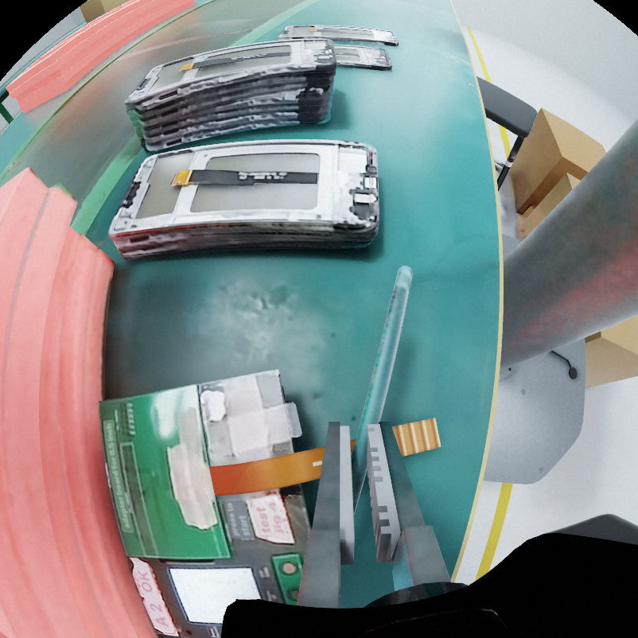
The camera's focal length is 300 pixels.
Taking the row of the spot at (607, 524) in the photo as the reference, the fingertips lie above it.
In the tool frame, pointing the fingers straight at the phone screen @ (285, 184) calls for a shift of 1.5 in to the left and 3.8 in up.
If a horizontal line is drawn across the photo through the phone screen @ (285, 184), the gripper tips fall below it.
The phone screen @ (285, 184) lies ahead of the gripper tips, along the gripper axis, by 3.8 in.
